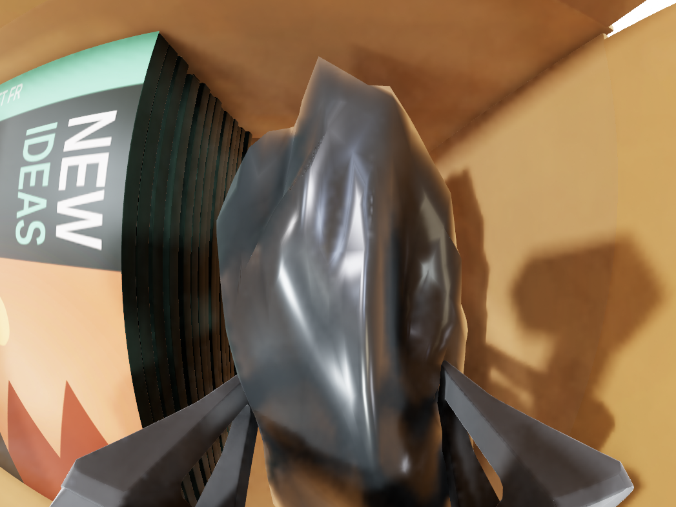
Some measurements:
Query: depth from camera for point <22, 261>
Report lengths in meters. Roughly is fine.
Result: Approx. 0.10 meters.
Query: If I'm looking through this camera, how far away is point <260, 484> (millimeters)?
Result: Approx. 197 millimeters.
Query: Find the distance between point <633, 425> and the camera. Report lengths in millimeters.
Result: Approx. 48 millimeters.
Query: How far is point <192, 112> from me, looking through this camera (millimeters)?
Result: Approx. 138 millimeters.
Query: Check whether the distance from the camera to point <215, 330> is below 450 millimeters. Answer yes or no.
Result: Yes.
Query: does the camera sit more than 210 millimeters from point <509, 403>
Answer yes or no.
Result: No.
